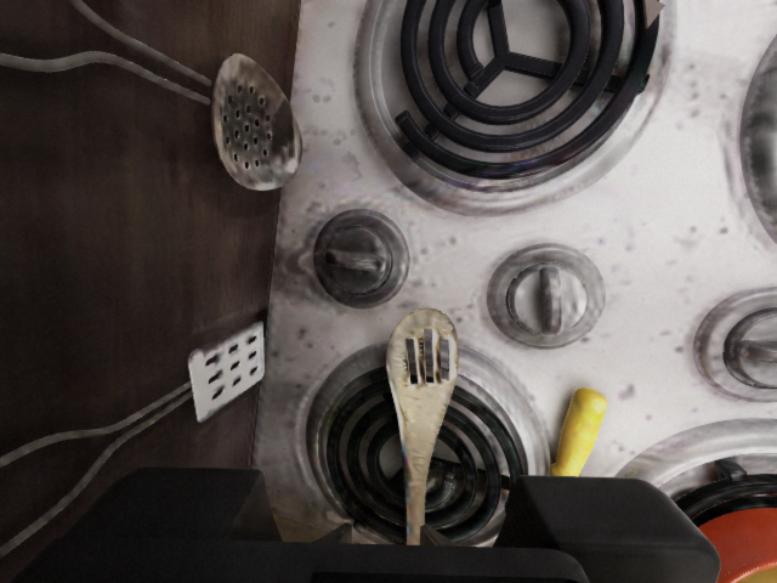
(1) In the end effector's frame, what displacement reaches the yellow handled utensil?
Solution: right by 9.3 cm, up by 3.5 cm, forward by 3.6 cm
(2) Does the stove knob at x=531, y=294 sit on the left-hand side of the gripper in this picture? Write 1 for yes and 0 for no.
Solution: 0
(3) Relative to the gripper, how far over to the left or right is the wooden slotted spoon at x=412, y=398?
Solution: right by 1.2 cm
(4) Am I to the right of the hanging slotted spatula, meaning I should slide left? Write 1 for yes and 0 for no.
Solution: 1
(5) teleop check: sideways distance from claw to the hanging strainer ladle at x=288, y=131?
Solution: left by 4.5 cm
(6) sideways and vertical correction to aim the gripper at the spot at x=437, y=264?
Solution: right by 2.6 cm, up by 9.7 cm
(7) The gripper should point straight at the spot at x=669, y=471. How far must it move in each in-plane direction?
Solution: right by 13.5 cm, up by 0.5 cm
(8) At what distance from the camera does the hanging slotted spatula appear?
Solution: 15.6 cm
